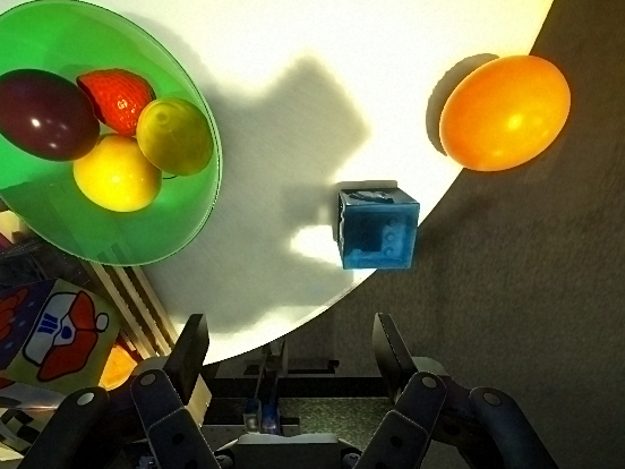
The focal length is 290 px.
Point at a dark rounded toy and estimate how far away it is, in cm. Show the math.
Position in the image: (40, 130)
Edge pixels: (25, 151), (62, 77)
Size in pixels = √((62 − 25)² + (151 − 77)²) = 83 px
Real size ≈ 5.1 cm
Depth = focal length × real size / size in pixels = 290 × 5.1 / 83 = 17.8 cm
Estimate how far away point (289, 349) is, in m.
1.746
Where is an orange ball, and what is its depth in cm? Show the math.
Position in the image: (481, 138)
Edge pixels: (481, 66), (528, 160)
Size in pixels = √((528 − 481)² + (160 − 66)²) = 105 px
Real size ≈ 6.8 cm
Depth = focal length × real size / size in pixels = 290 × 6.8 / 105 = 18.8 cm
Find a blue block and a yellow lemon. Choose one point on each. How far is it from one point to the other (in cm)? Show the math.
Blue block: at (374, 236), depth ≈ 22.5 cm
Yellow lemon: at (183, 127), depth ≈ 18.8 cm
Difference in the image plane ≈ 15.2 cm
Depth difference = 22.5 − 18.8 = 3.7 cm
Distance = √(difference in the image plane² + depth difference²) = √(15.2² + 3.7²) = 15.6 cm
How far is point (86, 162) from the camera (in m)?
0.202
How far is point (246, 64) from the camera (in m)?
0.223
